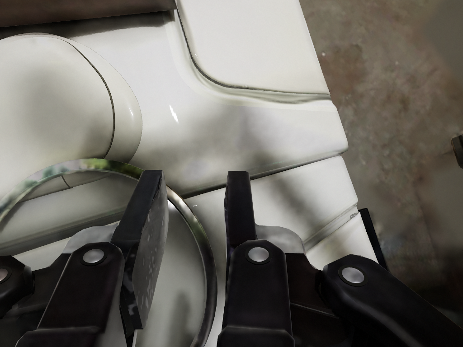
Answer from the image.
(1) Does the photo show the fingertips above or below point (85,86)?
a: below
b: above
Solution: a
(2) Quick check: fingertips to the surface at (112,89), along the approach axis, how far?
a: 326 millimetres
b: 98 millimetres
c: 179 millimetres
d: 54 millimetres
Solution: c
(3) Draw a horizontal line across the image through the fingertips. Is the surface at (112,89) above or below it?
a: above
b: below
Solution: a
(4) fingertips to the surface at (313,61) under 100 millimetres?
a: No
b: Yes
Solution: a
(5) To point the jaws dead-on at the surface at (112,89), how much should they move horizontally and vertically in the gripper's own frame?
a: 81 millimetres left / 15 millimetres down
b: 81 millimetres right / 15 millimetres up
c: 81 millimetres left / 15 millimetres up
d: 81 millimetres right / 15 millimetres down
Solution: a
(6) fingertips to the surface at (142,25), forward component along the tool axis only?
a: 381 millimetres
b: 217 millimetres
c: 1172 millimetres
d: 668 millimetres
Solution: b
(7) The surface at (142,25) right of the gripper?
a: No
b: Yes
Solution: a
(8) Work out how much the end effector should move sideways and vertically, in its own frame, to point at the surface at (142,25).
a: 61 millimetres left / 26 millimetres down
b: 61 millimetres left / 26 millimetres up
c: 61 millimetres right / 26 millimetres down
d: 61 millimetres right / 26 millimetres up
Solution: b
